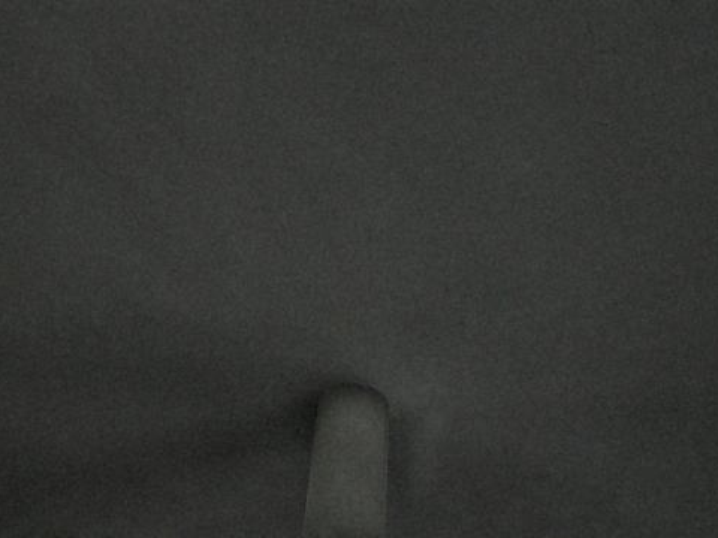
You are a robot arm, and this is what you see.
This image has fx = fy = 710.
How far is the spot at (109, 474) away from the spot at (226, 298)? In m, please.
0.039
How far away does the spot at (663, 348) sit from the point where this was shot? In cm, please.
6.7
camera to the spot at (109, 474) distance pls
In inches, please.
3.5
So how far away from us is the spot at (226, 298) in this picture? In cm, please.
6.6
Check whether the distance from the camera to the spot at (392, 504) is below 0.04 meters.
nope
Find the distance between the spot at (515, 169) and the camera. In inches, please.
2.1
